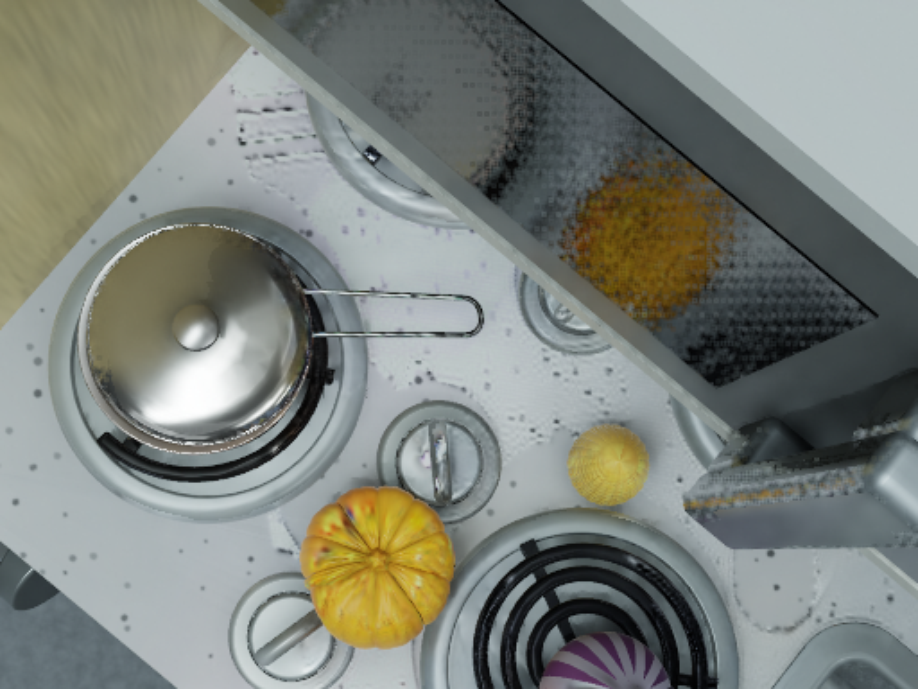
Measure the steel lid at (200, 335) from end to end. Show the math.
Actual size: about 8.9 cm
Edges: (86, 335), (311, 335)
Apparent size = 311 - 86 = 225 px
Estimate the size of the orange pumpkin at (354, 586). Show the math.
Actual size: about 6.2 cm
Edges: (318, 511), (385, 649)
Apparent size = sqrt((385 - 318)^2 + (649 - 511)^2) = 153 px
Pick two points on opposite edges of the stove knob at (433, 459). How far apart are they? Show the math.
Actual size: about 3.5 cm
Edges: (401, 443), (476, 480)
Apparent size = sqrt((476 - 401)^2 + (480 - 443)^2) = 84 px
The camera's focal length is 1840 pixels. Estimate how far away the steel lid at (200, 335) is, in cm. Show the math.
Depth = focal length * actual size / apparent size = 1840 * 8.9 / 225 = 72.8 cm
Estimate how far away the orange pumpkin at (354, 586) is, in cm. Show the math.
Depth = focal length * actual size / apparent size = 1840 * 6.2 / 153 = 74.6 cm
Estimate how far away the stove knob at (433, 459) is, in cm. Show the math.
Depth = focal length * actual size / apparent size = 1840 * 3.5 / 84 = 76.7 cm
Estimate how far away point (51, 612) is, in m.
1.298
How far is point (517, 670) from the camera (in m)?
0.771
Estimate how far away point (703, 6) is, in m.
0.285
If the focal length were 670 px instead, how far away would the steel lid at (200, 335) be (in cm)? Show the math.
Depth = focal length * actual size / apparent size = 670 * 8.9 / 225 = 26.5 cm
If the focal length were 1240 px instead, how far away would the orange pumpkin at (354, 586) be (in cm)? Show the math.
Depth = focal length * actual size / apparent size = 1240 * 6.2 / 153 = 50.2 cm
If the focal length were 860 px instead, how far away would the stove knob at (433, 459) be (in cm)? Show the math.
Depth = focal length * actual size / apparent size = 860 * 3.5 / 84 = 35.8 cm
